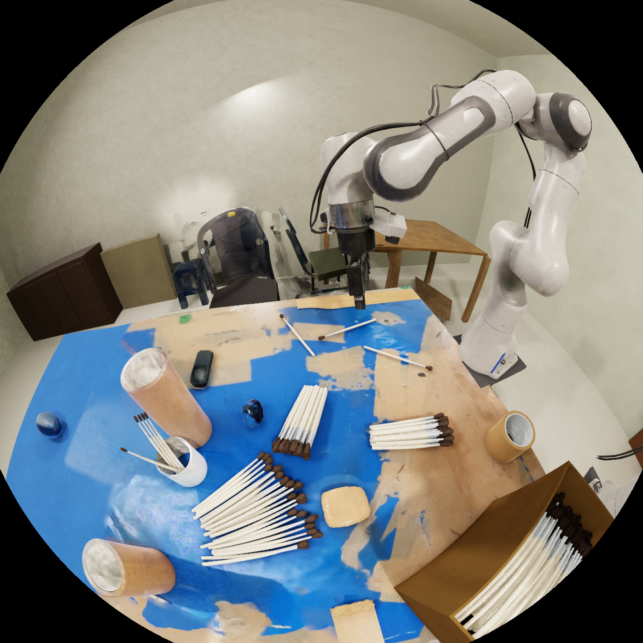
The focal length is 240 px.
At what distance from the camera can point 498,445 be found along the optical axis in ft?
1.198

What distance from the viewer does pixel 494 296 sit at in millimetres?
481

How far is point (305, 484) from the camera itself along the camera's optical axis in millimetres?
381

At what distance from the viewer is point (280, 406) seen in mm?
516

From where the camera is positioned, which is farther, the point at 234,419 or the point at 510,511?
the point at 234,419

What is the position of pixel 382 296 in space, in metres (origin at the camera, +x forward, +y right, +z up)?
(0.839, 0.215, 0.090)

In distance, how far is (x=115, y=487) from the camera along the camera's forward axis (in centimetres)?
30.7

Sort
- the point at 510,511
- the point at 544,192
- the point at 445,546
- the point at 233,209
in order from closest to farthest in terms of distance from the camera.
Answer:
the point at 510,511, the point at 445,546, the point at 544,192, the point at 233,209

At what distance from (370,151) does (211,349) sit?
2.025 feet

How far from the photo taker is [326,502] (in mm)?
336

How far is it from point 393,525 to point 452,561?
135 mm

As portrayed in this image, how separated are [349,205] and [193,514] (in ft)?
2.098

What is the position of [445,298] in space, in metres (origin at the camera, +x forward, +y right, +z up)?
(2.083, 1.169, 0.215)

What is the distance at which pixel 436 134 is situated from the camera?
0.795 feet

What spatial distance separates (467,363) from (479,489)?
347mm

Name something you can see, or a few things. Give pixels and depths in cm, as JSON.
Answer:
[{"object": "tan tape roll", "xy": [498, 444], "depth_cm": 36.7}, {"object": "black rounded block", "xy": [199, 382], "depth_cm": 53.7}]

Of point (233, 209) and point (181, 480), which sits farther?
point (233, 209)

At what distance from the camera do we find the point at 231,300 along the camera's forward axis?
136.3 cm
